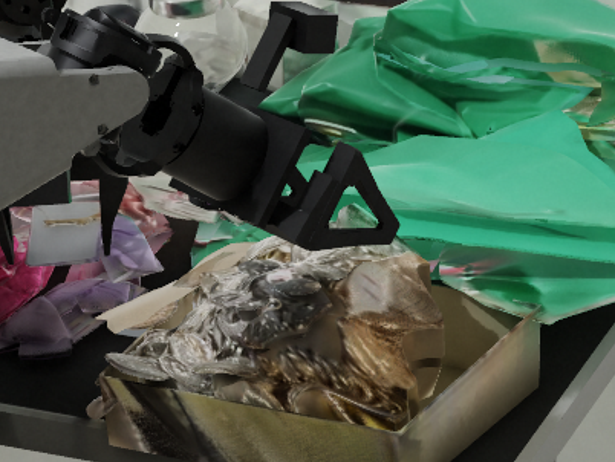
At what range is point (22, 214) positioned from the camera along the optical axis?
248.3 centimetres

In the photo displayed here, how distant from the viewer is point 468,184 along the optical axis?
2.395 meters

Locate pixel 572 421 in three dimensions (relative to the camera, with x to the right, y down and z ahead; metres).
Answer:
(0.177, 0.127, 2.261)

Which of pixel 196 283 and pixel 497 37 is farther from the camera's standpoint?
pixel 497 37

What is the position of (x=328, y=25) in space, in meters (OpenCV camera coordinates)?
(0.012, -0.124, 2.046)

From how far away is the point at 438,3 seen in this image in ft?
8.485

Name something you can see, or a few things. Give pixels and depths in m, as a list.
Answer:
- green bags [513, 196]: 2.366 m
- folded green bag [502, 22]: 2.562 m
- gold tray [237, 435]: 2.185 m

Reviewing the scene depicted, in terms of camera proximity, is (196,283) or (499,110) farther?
(499,110)

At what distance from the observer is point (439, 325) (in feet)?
7.217

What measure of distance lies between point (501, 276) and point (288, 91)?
0.434m

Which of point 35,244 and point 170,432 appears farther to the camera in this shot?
point 35,244

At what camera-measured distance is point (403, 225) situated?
226.8 cm

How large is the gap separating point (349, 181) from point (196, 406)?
9.33 inches

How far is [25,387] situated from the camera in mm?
2315

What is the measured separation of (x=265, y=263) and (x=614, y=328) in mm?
273

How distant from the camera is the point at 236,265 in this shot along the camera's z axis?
230.9 centimetres

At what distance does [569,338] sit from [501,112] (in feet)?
0.897

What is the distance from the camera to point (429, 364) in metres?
2.227
